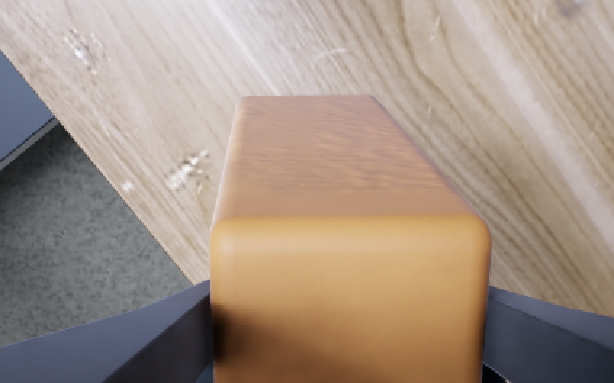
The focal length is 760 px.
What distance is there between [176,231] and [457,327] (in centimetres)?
35.9

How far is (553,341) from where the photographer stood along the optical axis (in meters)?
0.08

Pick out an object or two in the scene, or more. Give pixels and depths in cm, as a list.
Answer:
- orange brick block [344, 273]: 9.9 cm

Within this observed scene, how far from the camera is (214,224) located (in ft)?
0.33

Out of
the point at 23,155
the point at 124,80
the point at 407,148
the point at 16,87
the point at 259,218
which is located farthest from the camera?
the point at 23,155

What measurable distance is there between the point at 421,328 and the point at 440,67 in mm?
336

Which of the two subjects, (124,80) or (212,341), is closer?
(212,341)

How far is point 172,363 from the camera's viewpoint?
0.259 ft

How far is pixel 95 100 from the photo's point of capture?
42.5 centimetres

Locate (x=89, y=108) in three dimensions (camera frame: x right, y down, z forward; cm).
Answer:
(-12.2, -4.7, 42.6)

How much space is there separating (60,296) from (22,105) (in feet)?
1.56

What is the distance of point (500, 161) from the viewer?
436 mm

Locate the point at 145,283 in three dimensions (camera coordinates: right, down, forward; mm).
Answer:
(-297, 170, 1396)

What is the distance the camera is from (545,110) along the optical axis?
16.83 inches

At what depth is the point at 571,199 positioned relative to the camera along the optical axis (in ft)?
1.45

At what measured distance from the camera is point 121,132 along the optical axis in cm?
43.0

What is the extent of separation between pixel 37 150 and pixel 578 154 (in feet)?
3.57

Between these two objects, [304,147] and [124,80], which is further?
[124,80]
